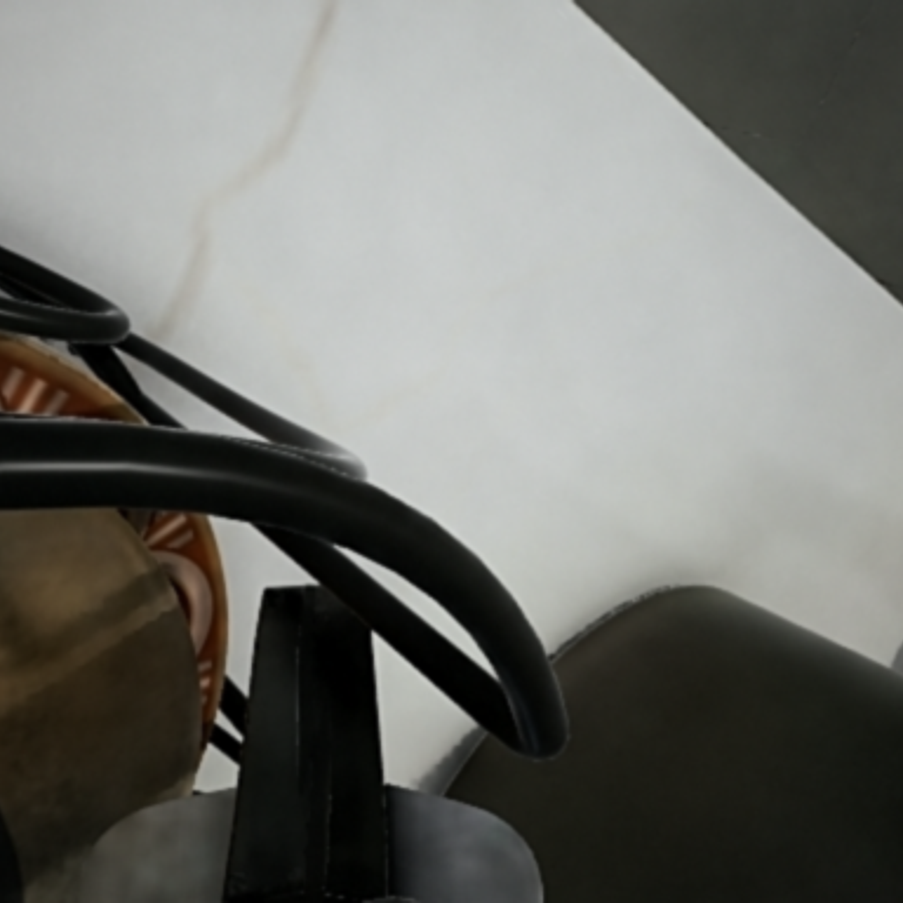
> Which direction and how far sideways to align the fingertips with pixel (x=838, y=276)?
right by 0.121 metres
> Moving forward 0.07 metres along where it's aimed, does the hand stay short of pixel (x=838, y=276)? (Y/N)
Y
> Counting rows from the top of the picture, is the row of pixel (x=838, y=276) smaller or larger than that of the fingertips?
smaller
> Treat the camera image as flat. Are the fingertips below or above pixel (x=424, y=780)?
above
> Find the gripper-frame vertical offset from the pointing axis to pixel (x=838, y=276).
down by 0.017 metres
